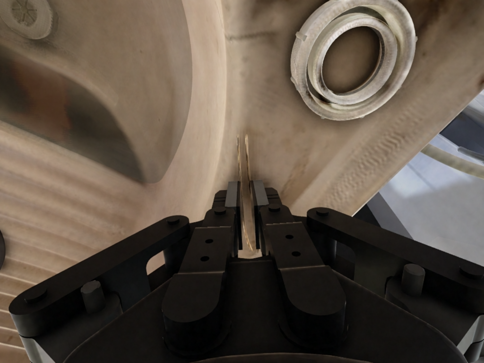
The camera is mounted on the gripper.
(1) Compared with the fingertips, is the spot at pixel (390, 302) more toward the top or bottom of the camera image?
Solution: The spot at pixel (390, 302) is nearer the bottom of the camera image than the fingertips.
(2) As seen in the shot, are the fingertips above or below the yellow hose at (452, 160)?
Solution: The fingertips appear below the yellow hose at (452, 160) in the shot.
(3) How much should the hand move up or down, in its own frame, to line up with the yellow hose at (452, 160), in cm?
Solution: You'd move 4.5 centimeters down.
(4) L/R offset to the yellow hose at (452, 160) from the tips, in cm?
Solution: Roughly 29.8 centimeters right.
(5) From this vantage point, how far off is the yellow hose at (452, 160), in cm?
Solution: About 40.2 centimeters from the camera.
